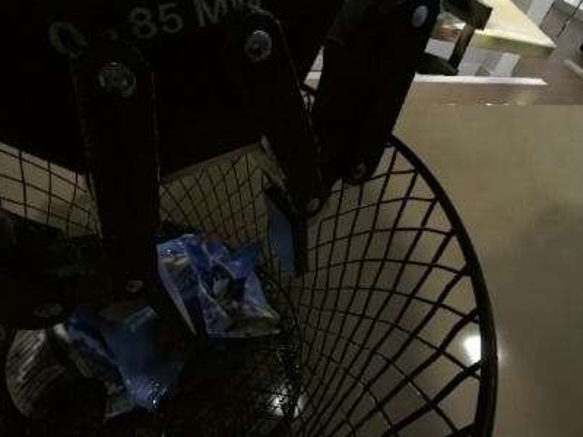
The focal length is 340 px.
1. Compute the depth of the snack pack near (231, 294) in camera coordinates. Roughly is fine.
5 inches
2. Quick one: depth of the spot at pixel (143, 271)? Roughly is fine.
4 inches
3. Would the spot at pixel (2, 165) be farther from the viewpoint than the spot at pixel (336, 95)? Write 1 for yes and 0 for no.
1
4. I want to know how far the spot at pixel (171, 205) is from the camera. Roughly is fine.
9 inches
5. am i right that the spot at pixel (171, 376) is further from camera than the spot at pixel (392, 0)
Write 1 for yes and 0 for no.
1
